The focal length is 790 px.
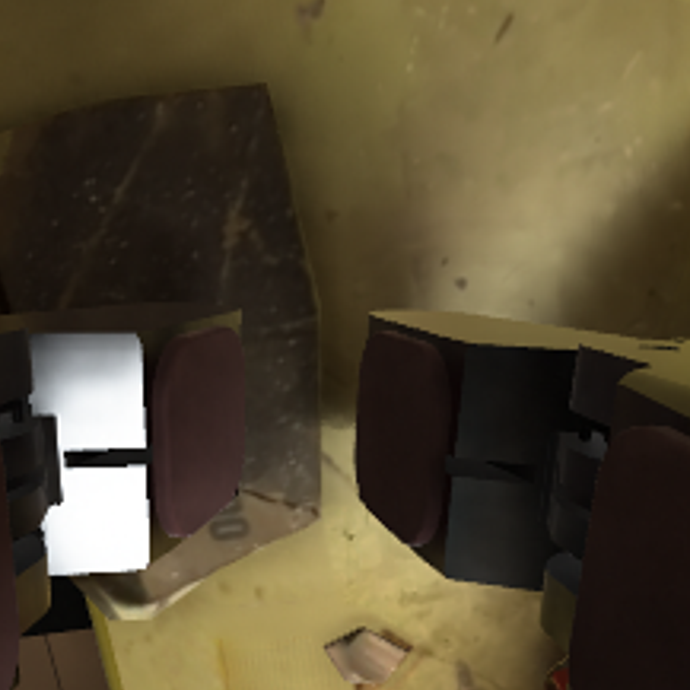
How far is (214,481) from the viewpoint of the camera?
122 mm

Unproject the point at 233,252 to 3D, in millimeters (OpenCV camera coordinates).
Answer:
(-24, -18, 174)

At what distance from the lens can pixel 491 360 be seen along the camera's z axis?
0.104m

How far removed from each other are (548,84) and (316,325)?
66 millimetres

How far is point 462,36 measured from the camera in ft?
0.572

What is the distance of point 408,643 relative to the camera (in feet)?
0.622

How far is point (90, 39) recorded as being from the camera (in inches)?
6.72

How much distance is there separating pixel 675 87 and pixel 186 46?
0.098 meters

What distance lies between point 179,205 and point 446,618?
115 millimetres

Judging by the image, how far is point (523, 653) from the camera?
0.191 m

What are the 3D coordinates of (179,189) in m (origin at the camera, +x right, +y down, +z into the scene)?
(-0.035, -0.030, 0.171)

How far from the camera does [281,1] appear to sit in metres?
0.172

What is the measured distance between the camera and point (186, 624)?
186 millimetres

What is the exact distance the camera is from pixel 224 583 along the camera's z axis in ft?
0.608

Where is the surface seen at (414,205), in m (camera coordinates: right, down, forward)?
(0.014, -0.027, 0.177)
